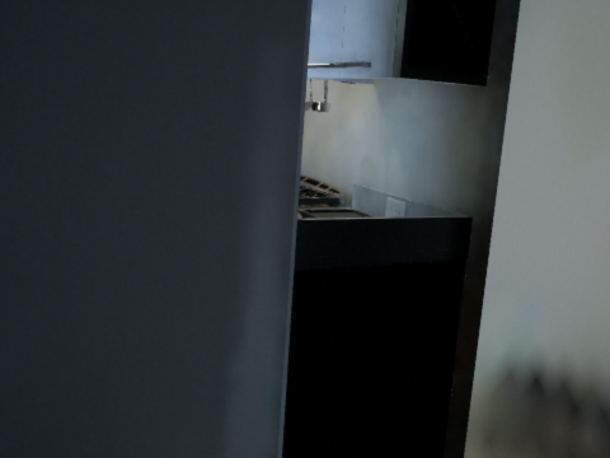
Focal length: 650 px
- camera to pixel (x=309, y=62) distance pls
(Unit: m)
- 2.31 m
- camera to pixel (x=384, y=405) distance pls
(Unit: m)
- 2.04 m
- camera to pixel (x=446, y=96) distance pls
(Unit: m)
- 2.14 m
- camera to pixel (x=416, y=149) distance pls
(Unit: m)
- 2.30 m
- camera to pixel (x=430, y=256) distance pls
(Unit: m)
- 1.99 m
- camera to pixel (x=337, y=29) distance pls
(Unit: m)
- 2.13 m
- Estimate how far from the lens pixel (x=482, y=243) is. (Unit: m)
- 2.00 m
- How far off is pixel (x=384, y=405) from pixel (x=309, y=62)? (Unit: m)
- 1.20 m
